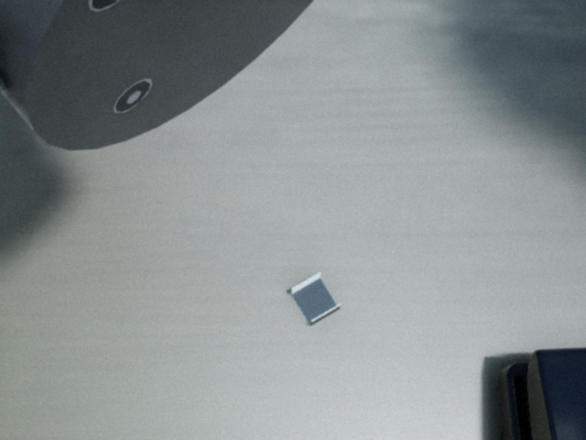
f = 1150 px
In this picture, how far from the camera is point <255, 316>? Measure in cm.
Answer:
About 35.0 centimeters.
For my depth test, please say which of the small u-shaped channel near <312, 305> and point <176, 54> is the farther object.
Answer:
The small u-shaped channel near <312, 305>.
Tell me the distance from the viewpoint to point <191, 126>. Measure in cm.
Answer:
About 36.9 centimeters.
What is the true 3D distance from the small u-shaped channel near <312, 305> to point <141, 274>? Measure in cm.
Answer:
About 5.3 centimeters.
